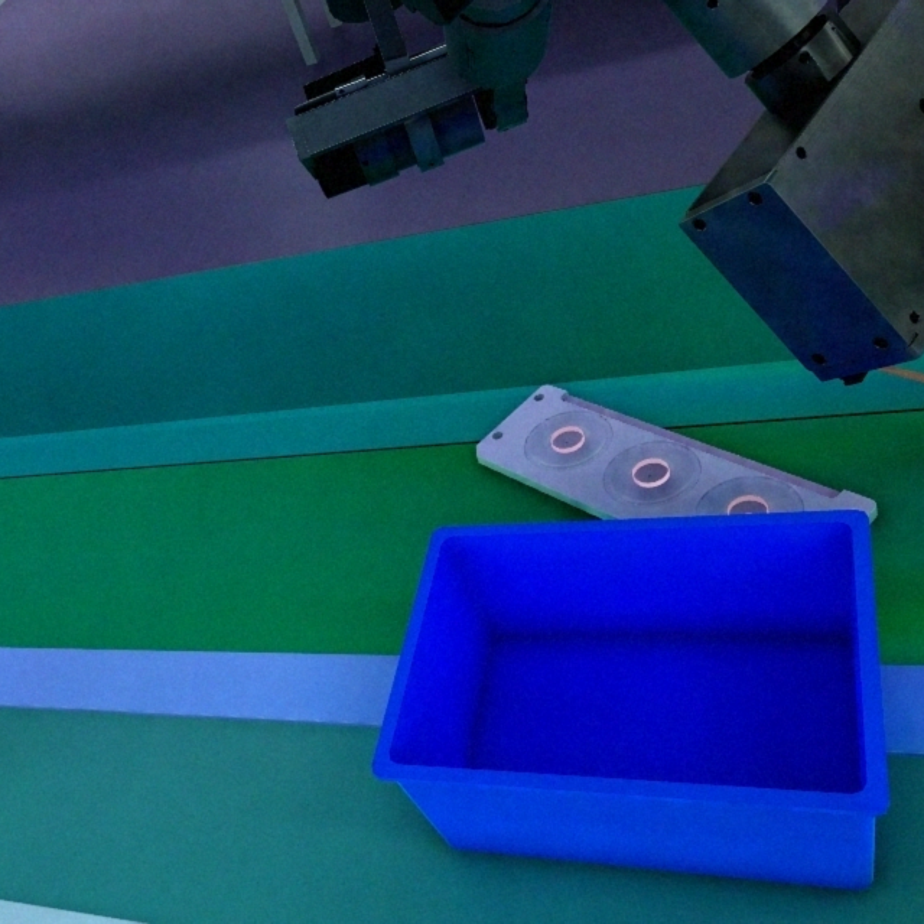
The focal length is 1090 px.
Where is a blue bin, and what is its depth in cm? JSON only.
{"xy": [640, 633], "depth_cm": 54.4}
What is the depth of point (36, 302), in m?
1.14
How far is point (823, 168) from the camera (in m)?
0.36
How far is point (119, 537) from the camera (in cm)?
78.3
